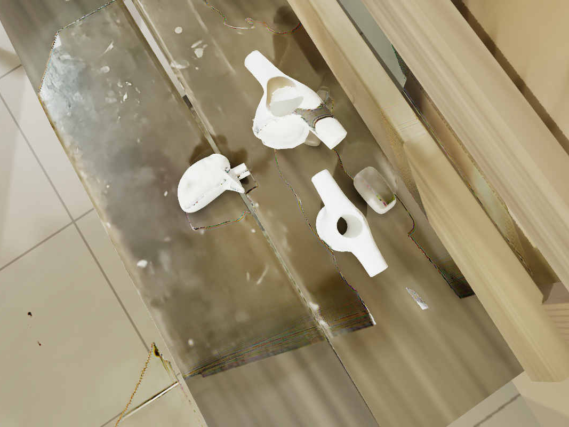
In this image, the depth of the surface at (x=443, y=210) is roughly 608 millimetres.
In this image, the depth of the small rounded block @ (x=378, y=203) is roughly 709 millimetres.
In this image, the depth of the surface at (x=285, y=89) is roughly 626 millimetres.
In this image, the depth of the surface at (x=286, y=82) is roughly 619 millimetres.
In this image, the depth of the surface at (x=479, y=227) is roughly 594 millimetres.
